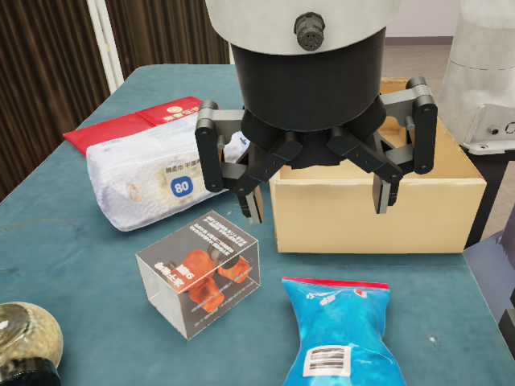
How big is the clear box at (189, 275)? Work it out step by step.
Physical size ≈ 13.8 cm
Edge pixels: (152, 304), (246, 232)
Size in the image = √((246 − 152)² + (304 − 232)²) = 118 px
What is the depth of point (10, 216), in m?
0.628
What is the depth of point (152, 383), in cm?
40.0
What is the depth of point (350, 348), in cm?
36.1
